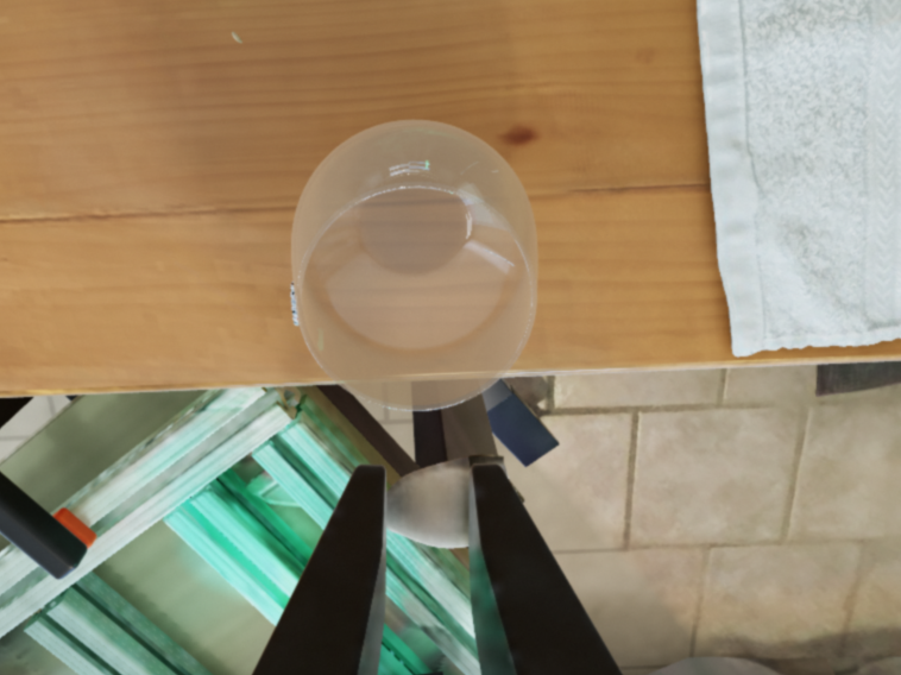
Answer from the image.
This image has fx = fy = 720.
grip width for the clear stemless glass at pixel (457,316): 7.0 centimetres
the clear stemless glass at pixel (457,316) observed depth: 29.6 centimetres
